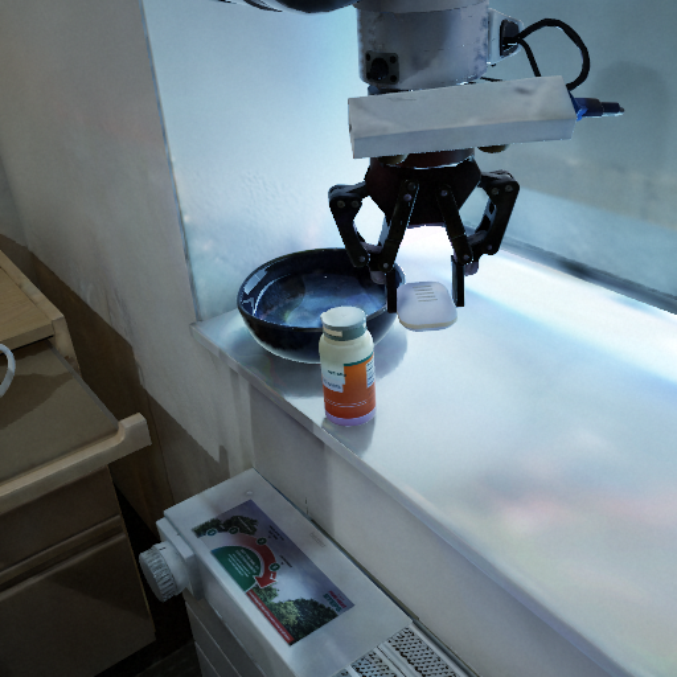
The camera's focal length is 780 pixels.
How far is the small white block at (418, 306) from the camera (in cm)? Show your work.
Actual size ≈ 4.6 cm
Edges: (396, 306), (456, 306)
Size in pixels = 456 − 396 = 60 px
Depth = focal length × actual size / size in pixels = 780 × 4.6 / 60 = 59.8 cm
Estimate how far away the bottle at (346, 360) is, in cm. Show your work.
Actual size ≈ 11.1 cm
Edges: (342, 307), (353, 425)
Size in pixels = √((353 − 342)² + (425 − 307)²) = 119 px
Depth = focal length × actual size / size in pixels = 780 × 11.1 / 119 = 72.8 cm
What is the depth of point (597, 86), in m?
0.78
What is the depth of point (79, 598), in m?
1.24
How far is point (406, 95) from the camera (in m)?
0.46
